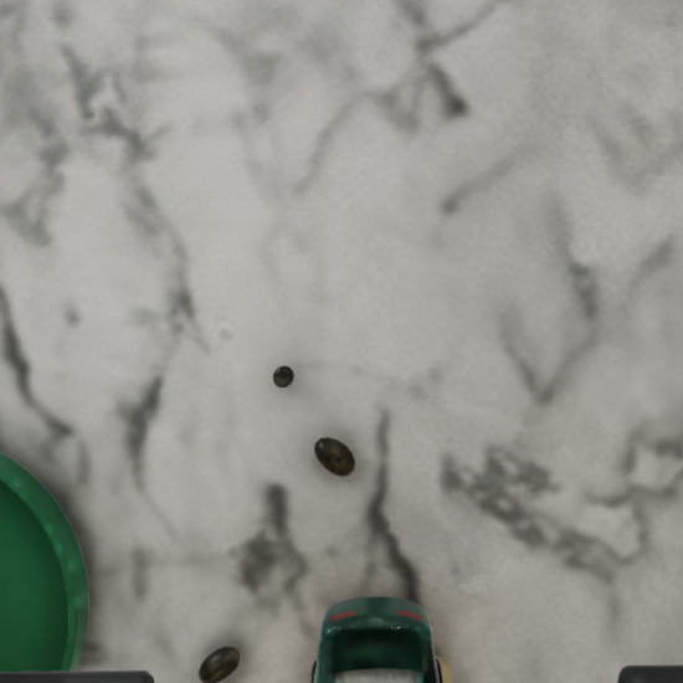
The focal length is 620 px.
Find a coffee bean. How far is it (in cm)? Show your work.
Pixel: (329, 456)
Opposite edges: (318, 439), (351, 472)
Span in the image = sqrt((351 - 318)^2 + (472 - 439)^2) = 47 px
True span: about 1.1 cm
Distance = focal length * true span / span in the image = 620 * 1.1 / 47 = 14.5 cm
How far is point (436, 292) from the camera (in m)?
0.16
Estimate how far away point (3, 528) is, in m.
0.15
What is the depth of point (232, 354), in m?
0.16
